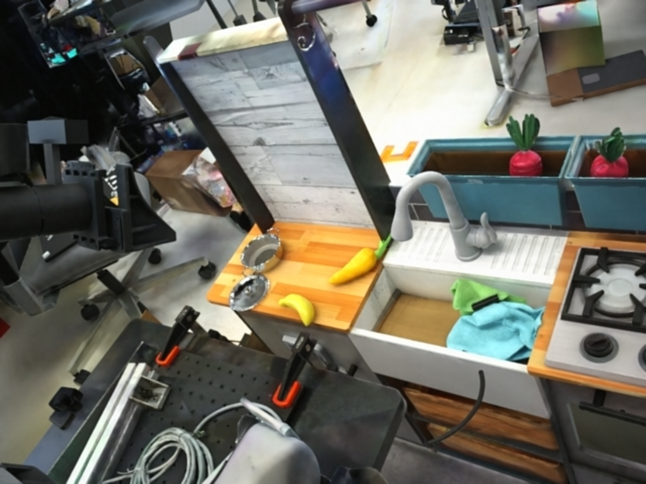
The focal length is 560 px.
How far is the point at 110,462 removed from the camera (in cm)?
82.3

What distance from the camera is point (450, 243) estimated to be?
1.064 meters

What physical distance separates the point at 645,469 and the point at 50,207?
1019 millimetres

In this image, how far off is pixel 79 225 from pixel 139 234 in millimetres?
66

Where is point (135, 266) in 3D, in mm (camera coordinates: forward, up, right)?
(2296, -100, -769)

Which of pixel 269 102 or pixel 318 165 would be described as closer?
pixel 269 102

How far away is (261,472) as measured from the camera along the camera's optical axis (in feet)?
1.846

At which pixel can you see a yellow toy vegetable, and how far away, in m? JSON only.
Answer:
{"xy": [353, 269], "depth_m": 1.085}

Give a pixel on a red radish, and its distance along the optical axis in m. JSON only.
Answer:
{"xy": [525, 158], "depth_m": 0.892}

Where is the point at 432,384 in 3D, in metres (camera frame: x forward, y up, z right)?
(1.038, -0.264, 0.203)

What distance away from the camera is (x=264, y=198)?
4.262 ft

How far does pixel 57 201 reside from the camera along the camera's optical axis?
0.602 m

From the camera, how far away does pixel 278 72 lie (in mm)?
956

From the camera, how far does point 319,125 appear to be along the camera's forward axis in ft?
3.323

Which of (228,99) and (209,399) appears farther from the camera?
(228,99)

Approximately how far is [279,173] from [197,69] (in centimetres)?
27.2

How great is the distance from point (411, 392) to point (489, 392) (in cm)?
24.6

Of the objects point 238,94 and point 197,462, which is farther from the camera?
point 238,94

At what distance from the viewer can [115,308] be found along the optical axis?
84.84 inches

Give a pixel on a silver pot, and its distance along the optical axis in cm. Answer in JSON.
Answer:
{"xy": [263, 245], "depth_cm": 129.2}
